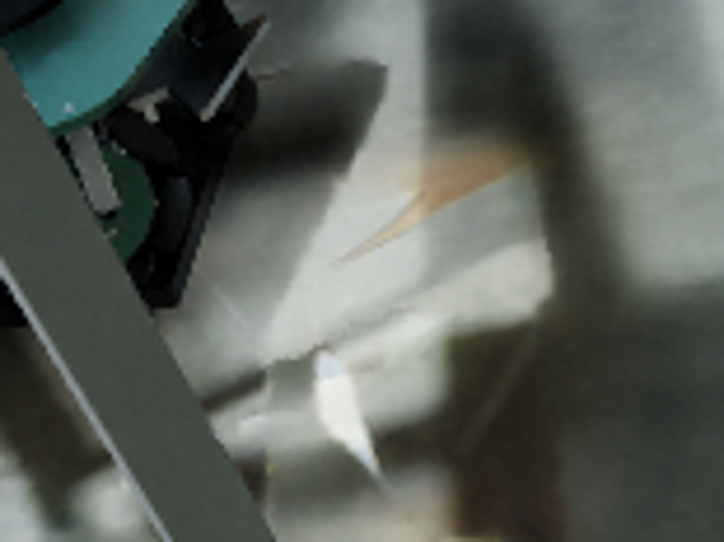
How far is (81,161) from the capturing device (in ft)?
4.002

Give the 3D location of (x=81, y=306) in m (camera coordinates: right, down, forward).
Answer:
(-0.111, 0.014, 0.641)

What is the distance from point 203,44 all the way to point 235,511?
0.793m

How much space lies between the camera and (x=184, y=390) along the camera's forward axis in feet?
2.241

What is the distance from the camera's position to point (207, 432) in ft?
2.290

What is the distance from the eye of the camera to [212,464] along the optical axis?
70.6 cm

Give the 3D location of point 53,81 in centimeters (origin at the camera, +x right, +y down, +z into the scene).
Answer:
(-24.0, -14.7, 125.0)

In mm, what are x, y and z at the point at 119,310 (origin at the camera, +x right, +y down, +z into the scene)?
(-97, 16, 651)

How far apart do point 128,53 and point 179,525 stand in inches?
24.56

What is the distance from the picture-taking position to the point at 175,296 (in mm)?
1408

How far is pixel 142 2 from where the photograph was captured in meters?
1.334

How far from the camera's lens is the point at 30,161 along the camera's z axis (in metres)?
0.605

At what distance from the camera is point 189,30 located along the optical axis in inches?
59.68

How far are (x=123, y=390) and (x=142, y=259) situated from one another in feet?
2.493

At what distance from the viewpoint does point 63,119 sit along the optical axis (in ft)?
3.912
